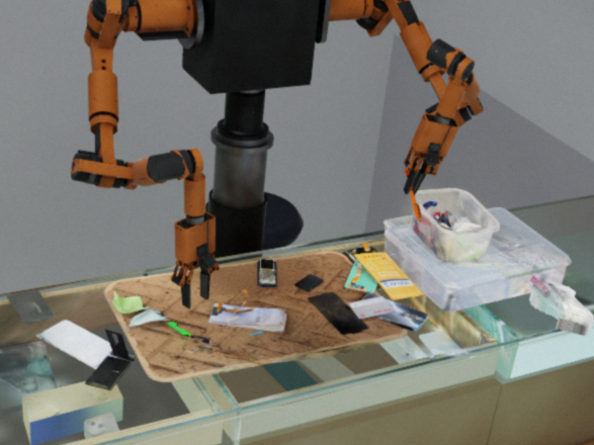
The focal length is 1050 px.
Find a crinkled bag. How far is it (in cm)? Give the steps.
Location: (569, 321)
Endpoints: (531, 277), (587, 329)
Size in the image = √((587 - 531)² + (329 - 277)²) = 76 px
Physical size ≈ 18.7 cm
Depth = focal length · physical size / size in the image = 1050 · 18.7 / 76 = 258.4 cm
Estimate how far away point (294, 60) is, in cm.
260.5
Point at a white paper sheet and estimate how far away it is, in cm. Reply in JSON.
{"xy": [61, 336], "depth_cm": 224.8}
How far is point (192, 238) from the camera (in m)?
2.144
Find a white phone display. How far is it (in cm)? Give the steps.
Location: (249, 315)
Endpoints: (210, 314), (285, 320)
Size in the image = √((285 - 210)² + (320 - 314)²) = 75 px
Physical size ≈ 16.9 cm
Depth = focal length · physical size / size in the image = 1050 · 16.9 / 75 = 236.6 cm
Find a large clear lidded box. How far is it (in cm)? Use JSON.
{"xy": [459, 297], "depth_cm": 250.4}
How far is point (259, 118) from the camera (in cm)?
269.3
